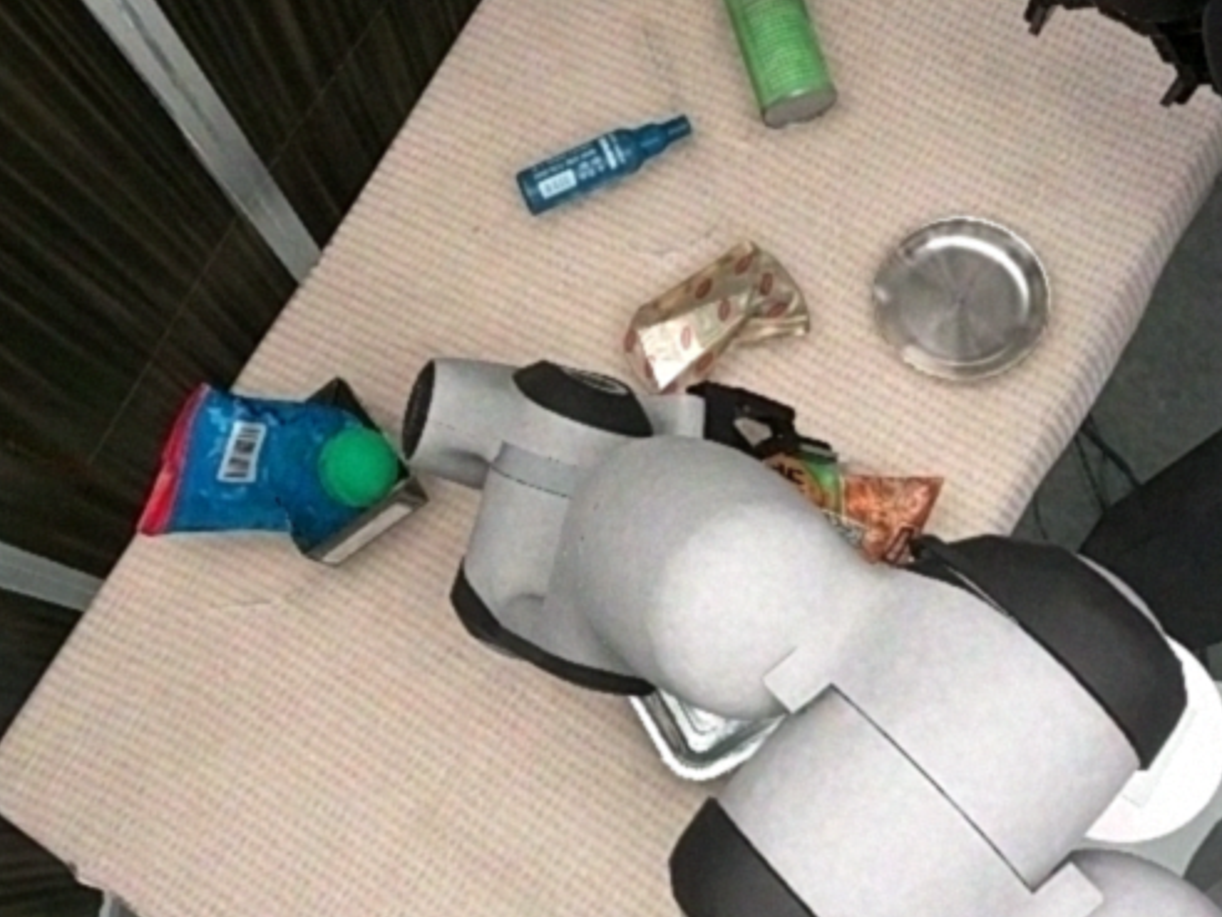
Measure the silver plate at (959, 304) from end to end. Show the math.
Actual size ≈ 13.8 cm
Opposite edges: (874, 299), (1050, 299)
Apparent size = 1050 - 874 = 176 px
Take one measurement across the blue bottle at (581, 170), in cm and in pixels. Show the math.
Actual size ≈ 10.7 cm
Opposite edges: (523, 196), (640, 144)
Apparent size = sqrt((640 - 523)^2 + (196 - 144)^2) = 128 px
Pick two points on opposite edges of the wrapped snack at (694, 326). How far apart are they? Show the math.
Actual size ≈ 15.3 cm
Opposite edges: (628, 360), (792, 278)
Apparent size = sqrt((792 - 628)^2 + (360 - 278)^2) = 183 px
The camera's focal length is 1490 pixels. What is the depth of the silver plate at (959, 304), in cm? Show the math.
Depth = focal length * actual size / apparent size = 1490 * 13.8 / 176 = 116.8 cm
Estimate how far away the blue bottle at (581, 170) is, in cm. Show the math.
Depth = focal length * actual size / apparent size = 1490 * 10.7 / 128 = 124.6 cm
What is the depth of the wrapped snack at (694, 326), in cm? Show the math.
Depth = focal length * actual size / apparent size = 1490 * 15.3 / 183 = 124.6 cm
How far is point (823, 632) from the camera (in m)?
0.58
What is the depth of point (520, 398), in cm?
91.3
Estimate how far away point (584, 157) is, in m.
1.25
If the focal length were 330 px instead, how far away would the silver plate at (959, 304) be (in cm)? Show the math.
Depth = focal length * actual size / apparent size = 330 * 13.8 / 176 = 25.9 cm
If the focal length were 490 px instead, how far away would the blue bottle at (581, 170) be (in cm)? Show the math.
Depth = focal length * actual size / apparent size = 490 * 10.7 / 128 = 41.0 cm
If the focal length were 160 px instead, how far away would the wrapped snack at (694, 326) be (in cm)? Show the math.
Depth = focal length * actual size / apparent size = 160 * 15.3 / 183 = 13.4 cm
